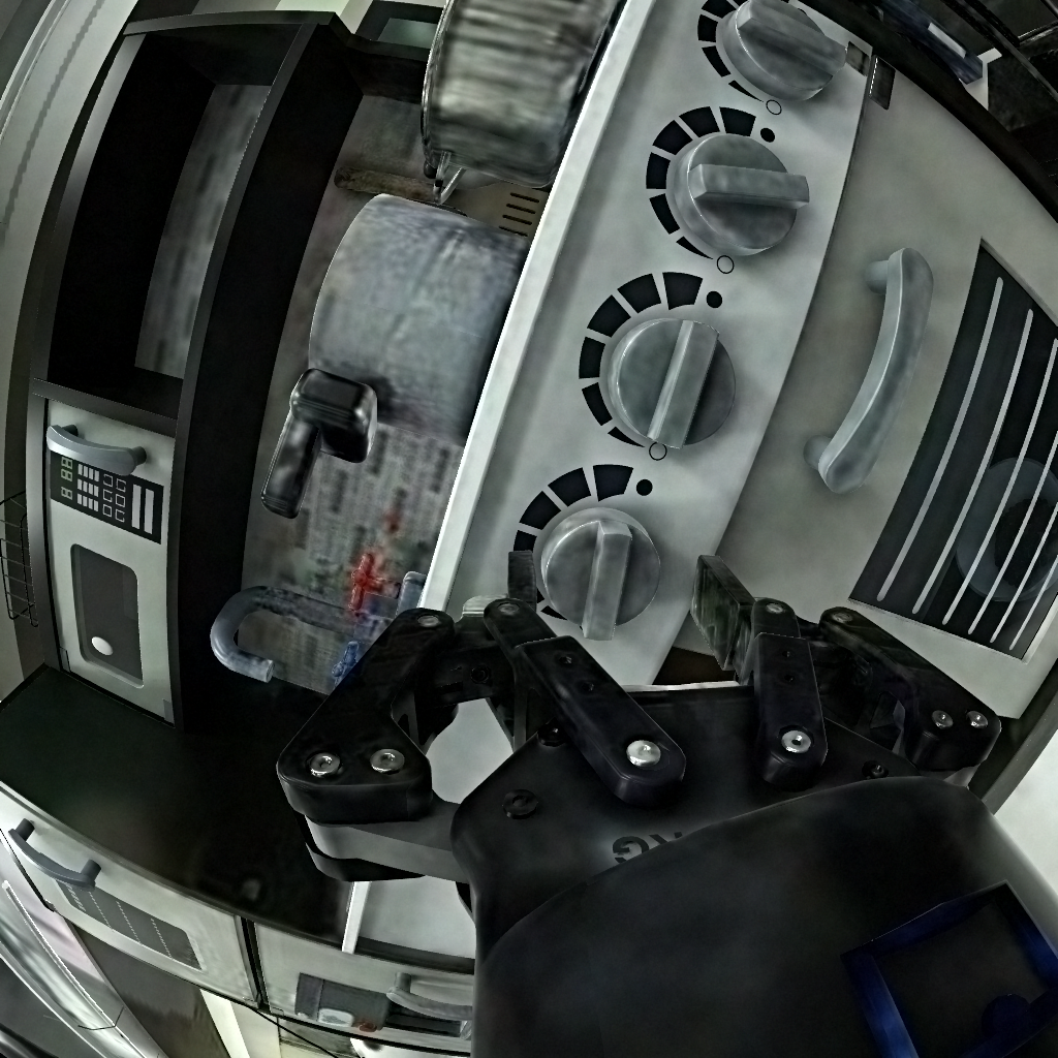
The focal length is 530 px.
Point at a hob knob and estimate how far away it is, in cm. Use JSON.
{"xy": [593, 589], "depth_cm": 17.0}
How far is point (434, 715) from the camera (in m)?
0.118
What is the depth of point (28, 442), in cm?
29.7
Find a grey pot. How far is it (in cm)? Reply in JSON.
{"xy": [435, 353], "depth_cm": 22.0}
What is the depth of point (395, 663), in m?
0.099
